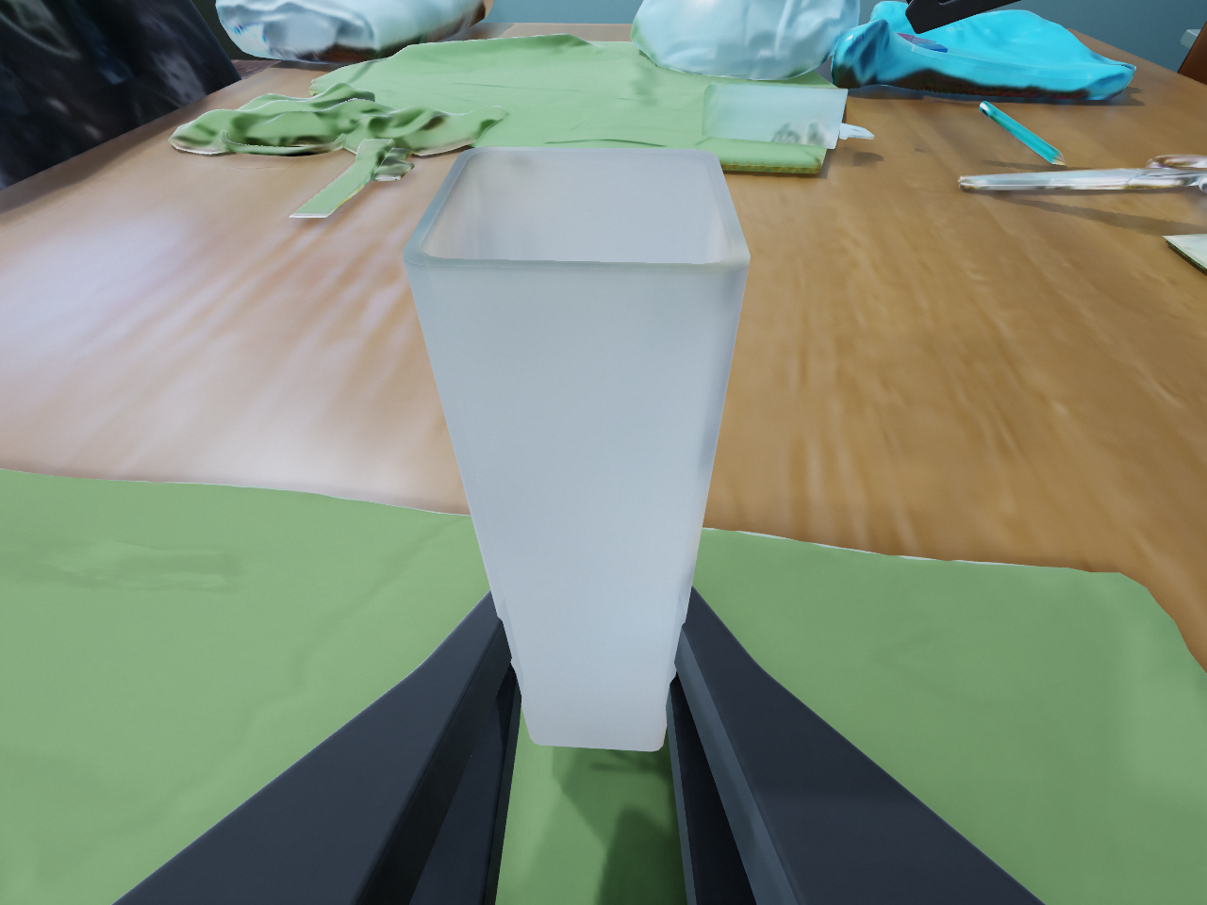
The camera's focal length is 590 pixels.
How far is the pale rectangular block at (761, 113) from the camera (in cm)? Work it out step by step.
True span ≈ 8.9 cm
Opposite edges: (703, 110), (841, 118)
Apparent span = sqrt((841 - 703)^2 + (118 - 110)^2) = 138 px
Depth = focal length * true span / apparent span = 590 * 8.9 / 138 = 38.1 cm
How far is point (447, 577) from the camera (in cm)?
15.5
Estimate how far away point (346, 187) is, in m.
0.352
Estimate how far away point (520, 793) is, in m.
0.119
